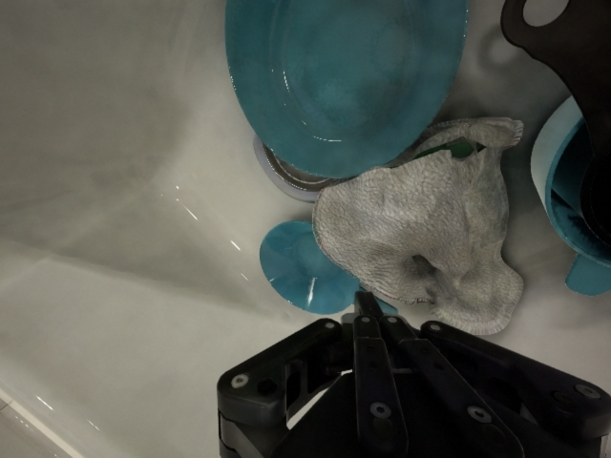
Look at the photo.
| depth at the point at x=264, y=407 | 7.1 cm |
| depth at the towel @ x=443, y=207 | 14.1 cm |
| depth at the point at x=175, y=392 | 20.9 cm |
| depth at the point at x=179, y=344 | 22.6 cm |
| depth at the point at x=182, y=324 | 23.5 cm |
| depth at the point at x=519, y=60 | 13.0 cm |
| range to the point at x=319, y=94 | 18.1 cm |
